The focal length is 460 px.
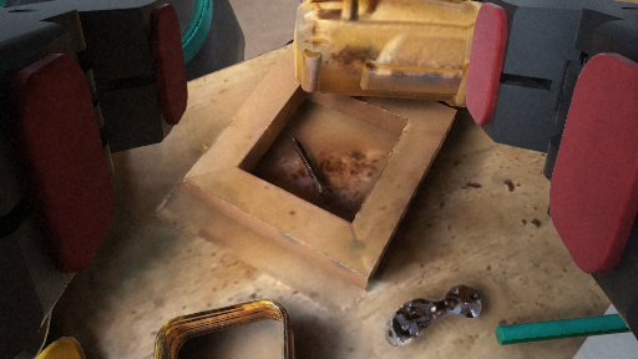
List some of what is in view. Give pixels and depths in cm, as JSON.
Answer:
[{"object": "green pencil", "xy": [575, 327], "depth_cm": 18.5}, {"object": "crumpled foil wrapper", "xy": [414, 317], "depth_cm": 18.9}, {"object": "dark screw", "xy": [323, 195], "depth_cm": 22.4}, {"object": "copper wire coil", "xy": [172, 335], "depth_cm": 17.6}]

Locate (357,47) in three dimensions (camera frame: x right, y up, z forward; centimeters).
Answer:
(1.8, 6.1, 21.2)

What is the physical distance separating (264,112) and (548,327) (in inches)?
6.36

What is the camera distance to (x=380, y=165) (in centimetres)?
23.8

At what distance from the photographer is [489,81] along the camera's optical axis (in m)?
0.13

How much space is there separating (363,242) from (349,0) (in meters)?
0.11

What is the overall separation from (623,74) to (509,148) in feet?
0.61

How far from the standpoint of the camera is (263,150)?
23.8cm

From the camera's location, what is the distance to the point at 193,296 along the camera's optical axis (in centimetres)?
20.1

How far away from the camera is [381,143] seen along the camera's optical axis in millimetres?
246

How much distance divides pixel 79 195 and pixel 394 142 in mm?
188

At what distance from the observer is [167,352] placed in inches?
6.86

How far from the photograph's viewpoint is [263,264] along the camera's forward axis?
0.21 metres

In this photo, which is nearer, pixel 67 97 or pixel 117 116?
pixel 67 97

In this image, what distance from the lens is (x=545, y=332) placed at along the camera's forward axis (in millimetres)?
184

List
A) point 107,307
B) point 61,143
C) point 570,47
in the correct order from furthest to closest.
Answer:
point 107,307, point 570,47, point 61,143

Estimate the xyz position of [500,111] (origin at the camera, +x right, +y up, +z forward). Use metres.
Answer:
(0.052, 0.019, 0.131)

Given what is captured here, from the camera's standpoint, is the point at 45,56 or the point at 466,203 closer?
the point at 45,56
